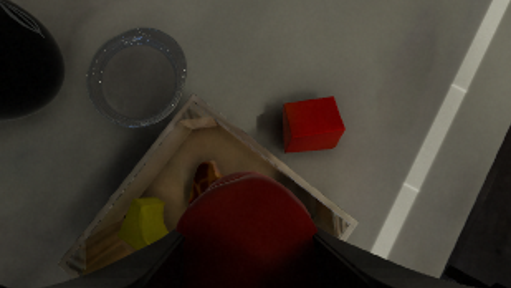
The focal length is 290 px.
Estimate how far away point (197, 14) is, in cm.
26.1
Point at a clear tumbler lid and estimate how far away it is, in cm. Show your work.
Pixel: (143, 72)
Opposite edges: (86, 76), (186, 76)
Span in the image = 186 − 86 = 100 px
Actual span ≈ 8.3 cm
Depth = focal length × actual span ÷ span in the image = 290 × 8.3 ÷ 100 = 24.1 cm
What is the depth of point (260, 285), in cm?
8.5
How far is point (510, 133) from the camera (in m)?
1.104
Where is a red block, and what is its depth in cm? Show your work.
Pixel: (321, 133)
Opposite edges: (282, 127), (342, 121)
Span in the image = √((342 − 282)² + (127 − 121)²) = 60 px
Actual span ≈ 4.3 cm
Depth = focal length × actual span ÷ span in the image = 290 × 4.3 ÷ 60 = 20.8 cm
